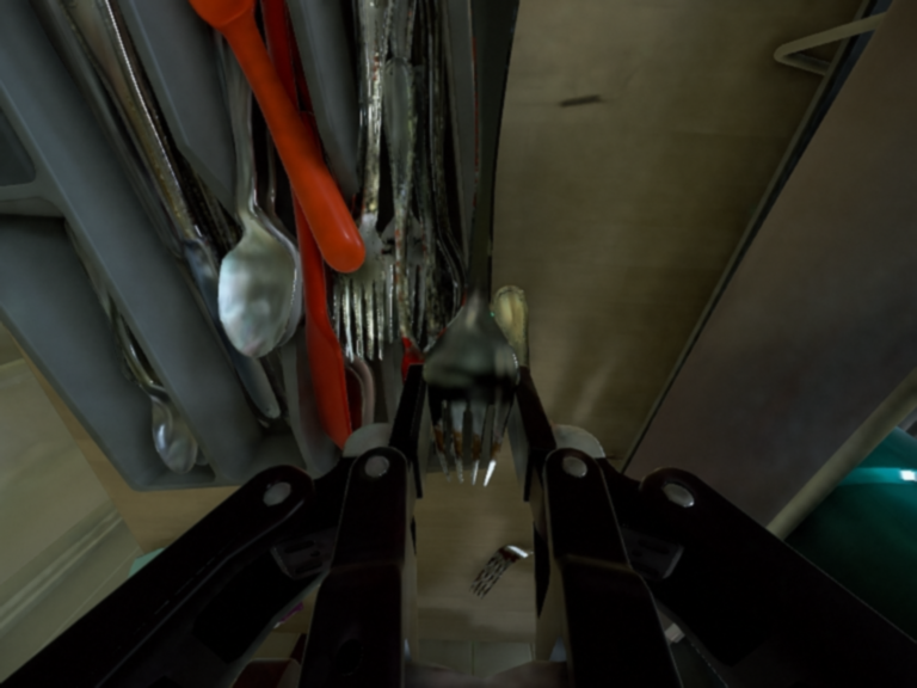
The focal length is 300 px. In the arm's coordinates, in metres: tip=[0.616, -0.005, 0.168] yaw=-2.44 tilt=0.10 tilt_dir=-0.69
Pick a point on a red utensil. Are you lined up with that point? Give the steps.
Red utensil: at (318, 341)
Where the gripper would land: (466, 306)
Offset right in the picture ≈ -0.084 m
Offset up in the picture ≈ -0.011 m
Picture right, in the arm's axes = (cos(yaw), sin(yaw)) = (cos(-2.44), sin(-2.44)) = (-0.764, -0.645)
Picture up, in the arm's axes = (-sin(yaw), cos(yaw)) = (0.645, -0.764)
Move = offset right × picture right + offset up × picture up = -0.084 × (-0.764, -0.645) + (-0.011) × (0.645, -0.764) = (0.057, 0.063) m
Target = tip + move = (0.616, -0.005) + (0.057, 0.063) = (0.673, 0.058) m
Distance to move = √(0.057² + 0.063²) = 0.085 m
Lined up (within 0.02 m)? 0.085 ≥ 0.02, so no
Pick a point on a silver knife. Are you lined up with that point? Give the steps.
Silver knife: at (109, 60)
Where the gripper would land: (466, 306)
Offset right in the picture ≈ -0.154 m
Offset up in the picture ≈ 0.115 m
Picture right, in the arm's axes = (cos(yaw), sin(yaw)) = (cos(-2.44), sin(-2.44)) = (-0.764, -0.645)
Picture up, in the arm's axes = (-sin(yaw), cos(yaw)) = (0.645, -0.764)
Move = offset right × picture right + offset up × picture up = -0.154 × (-0.764, -0.645) + 0.115 × (0.645, -0.764) = (0.192, 0.011) m
Target = tip + move = (0.616, -0.005) + (0.192, 0.011) = (0.808, 0.006) m
Distance to move = √(0.192² + 0.011²) = 0.192 m
Lined up (within 0.02 m)? 0.192 ≥ 0.02, so no
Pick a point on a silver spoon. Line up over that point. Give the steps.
Silver spoon: at (248, 266)
Where the gripper would land: (466, 306)
Offset right in the picture ≈ -0.120 m
Offset up in the picture ≈ 0.028 m
Picture right, in the arm's axes = (cos(yaw), sin(yaw)) = (cos(-2.44), sin(-2.44)) = (-0.764, -0.645)
Picture up, in the arm's axes = (-sin(yaw), cos(yaw)) = (0.645, -0.764)
Move = offset right × picture right + offset up × picture up = -0.120 × (-0.764, -0.645) + 0.028 × (0.645, -0.764) = (0.110, 0.056) m
Target = tip + move = (0.616, -0.005) + (0.110, 0.056) = (0.726, 0.051) m
Distance to move = √(0.110² + 0.056²) = 0.123 m
Lined up already (within 0.02 m)? 0.123 ≥ 0.02, so no
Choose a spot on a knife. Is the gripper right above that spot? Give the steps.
Knife: at (105, 114)
Where the gripper would land: (466, 306)
Offset right in the picture ≈ -0.171 m
Offset up in the picture ≈ 0.098 m
Picture right, in the arm's axes = (cos(yaw), sin(yaw)) = (cos(-2.44), sin(-2.44)) = (-0.764, -0.645)
Picture up, in the arm's axes = (-sin(yaw), cos(yaw)) = (0.645, -0.764)
Move = offset right × picture right + offset up × picture up = -0.171 × (-0.764, -0.645) + 0.098 × (0.645, -0.764) = (0.194, 0.035) m
Target = tip + move = (0.616, -0.005) + (0.194, 0.035) = (0.810, 0.030) m
Distance to move = √(0.194² + 0.035²) = 0.197 m
Lined up (within 0.02 m)? 0.197 ≥ 0.02, so no
